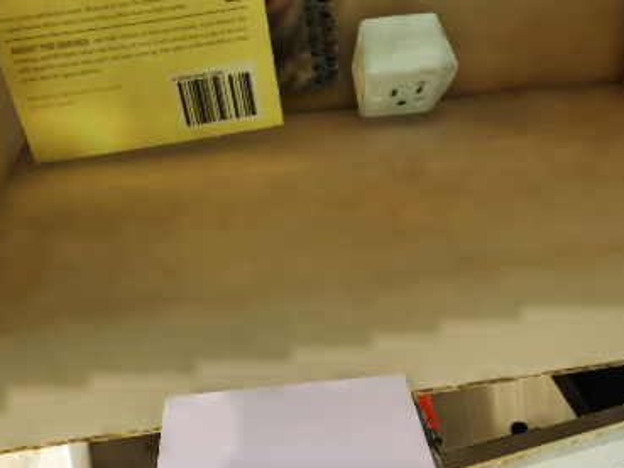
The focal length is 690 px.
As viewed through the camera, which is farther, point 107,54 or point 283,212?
point 107,54

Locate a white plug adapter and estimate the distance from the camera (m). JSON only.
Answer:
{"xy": [391, 85], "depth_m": 0.379}

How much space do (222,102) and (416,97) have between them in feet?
0.361

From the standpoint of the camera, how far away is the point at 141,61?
14.42 inches

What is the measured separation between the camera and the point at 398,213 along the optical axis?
1.033 ft

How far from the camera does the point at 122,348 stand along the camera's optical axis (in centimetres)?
24.3

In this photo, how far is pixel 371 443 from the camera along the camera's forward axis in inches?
6.00

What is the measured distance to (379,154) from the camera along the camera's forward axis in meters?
0.379

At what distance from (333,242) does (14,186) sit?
0.180 m

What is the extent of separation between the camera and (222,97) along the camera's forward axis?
0.381m

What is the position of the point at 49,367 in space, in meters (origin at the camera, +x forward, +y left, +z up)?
(0.237, 0.089, -0.046)

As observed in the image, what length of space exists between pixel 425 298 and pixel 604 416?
36.8 centimetres

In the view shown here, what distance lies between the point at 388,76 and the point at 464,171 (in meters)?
0.067

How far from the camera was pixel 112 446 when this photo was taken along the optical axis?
82.5 cm

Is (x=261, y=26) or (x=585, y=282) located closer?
(x=585, y=282)

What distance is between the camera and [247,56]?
0.373 m

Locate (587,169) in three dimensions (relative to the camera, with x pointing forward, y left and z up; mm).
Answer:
(342, -139, 32)
